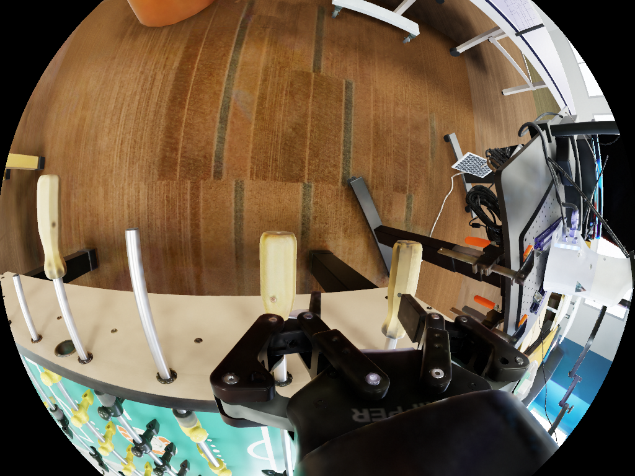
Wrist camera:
Of the pair the spot at (450,155) and the board @ (467,165), the one farther out is the spot at (450,155).
In camera coordinates, the clamp @ (491,258) has a depth of 36.2 cm.
The depth of the rod @ (139,290) is 16.6 cm.
